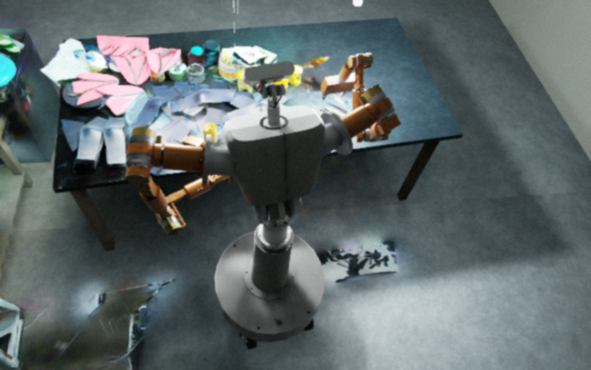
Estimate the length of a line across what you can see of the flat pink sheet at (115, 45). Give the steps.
True size ≈ 26.6 cm
Edges: (97, 45), (148, 47)
Size in the image = √((148 − 97)² + (47 − 45)²) = 51 px
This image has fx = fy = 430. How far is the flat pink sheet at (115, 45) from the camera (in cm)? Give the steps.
Distance from the camera = focal length × true size ÷ size in the image = 430 × 26.6 ÷ 51 = 224.3 cm
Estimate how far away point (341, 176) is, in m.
2.956
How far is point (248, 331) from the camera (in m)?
2.018
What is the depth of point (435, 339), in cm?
239.2
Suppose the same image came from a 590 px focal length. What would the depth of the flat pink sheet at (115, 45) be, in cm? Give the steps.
Distance from the camera = focal length × true size ÷ size in the image = 590 × 26.6 ÷ 51 = 307.7 cm
